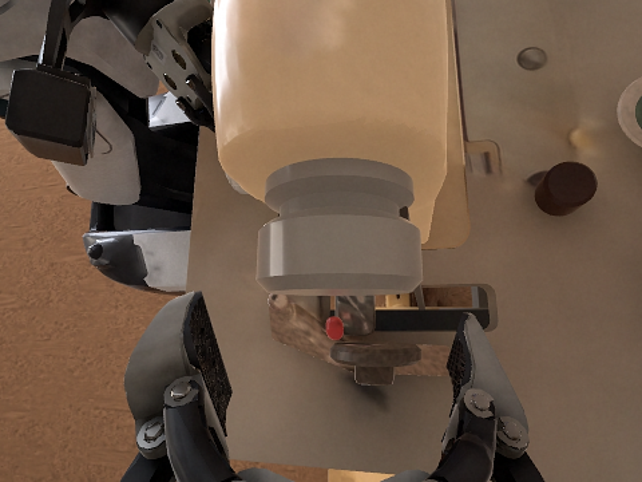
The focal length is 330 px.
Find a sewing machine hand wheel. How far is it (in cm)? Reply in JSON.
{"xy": [317, 240], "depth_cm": 11.8}
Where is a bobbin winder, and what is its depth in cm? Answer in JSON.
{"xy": [297, 330], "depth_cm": 31.9}
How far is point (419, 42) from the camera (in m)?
0.12
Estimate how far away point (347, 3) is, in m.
0.11
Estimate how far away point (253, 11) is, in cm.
11.8
